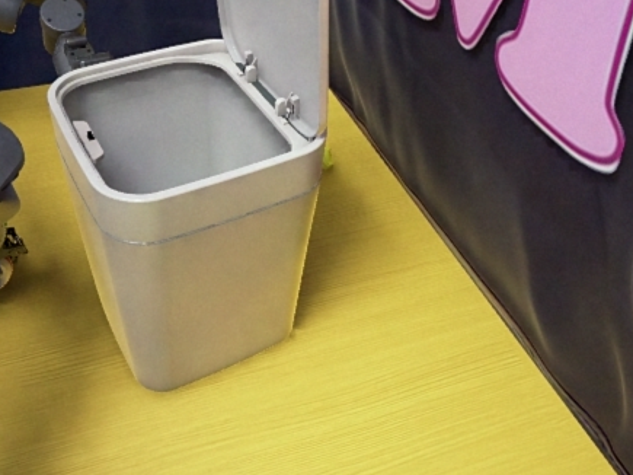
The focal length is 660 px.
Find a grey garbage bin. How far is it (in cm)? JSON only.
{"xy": [220, 121], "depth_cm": 78.5}
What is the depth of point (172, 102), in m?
0.74
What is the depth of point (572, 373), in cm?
72.4
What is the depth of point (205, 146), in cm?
79.9
